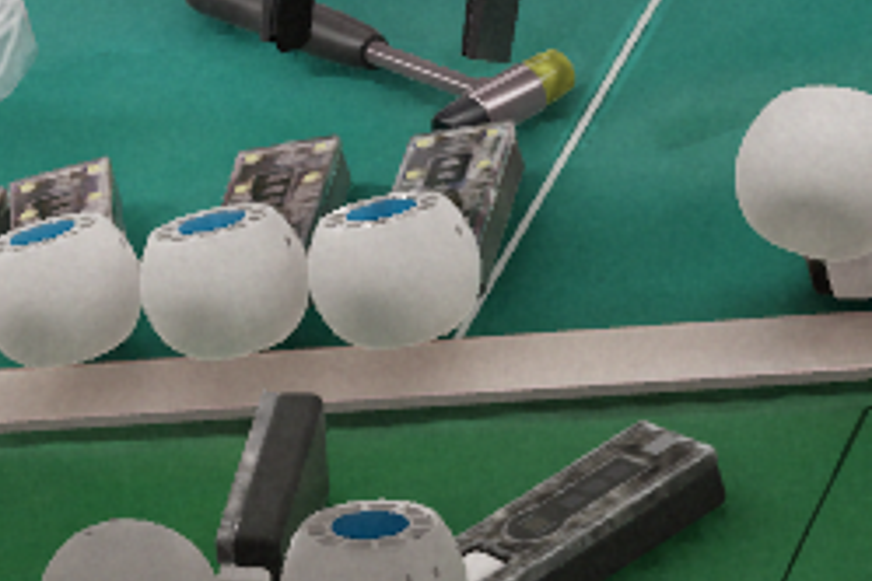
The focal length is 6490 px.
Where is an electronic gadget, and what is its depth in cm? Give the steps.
Location: (397, 278)
Edge pixels: (392, 193), (484, 293)
Size in the image = √((484 − 392)² + (293 − 193)²) = 136 px
True size ≈ 5.4 cm
Distance from the camera = focal length × true size / size in the image = 6490 × 5.4 / 136 = 257.7 cm
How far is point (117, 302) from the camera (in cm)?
249.3
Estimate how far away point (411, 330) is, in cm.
242.2
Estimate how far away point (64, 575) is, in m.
2.29
